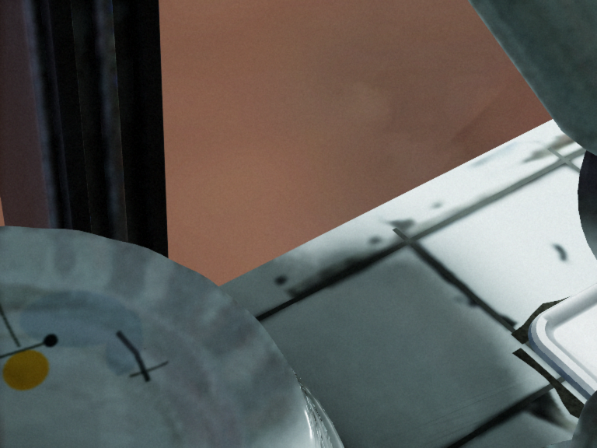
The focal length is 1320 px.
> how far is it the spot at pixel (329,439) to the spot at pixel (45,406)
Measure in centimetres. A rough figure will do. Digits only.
11
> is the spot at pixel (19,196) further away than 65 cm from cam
Yep
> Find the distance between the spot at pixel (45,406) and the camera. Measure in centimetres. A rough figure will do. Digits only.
50
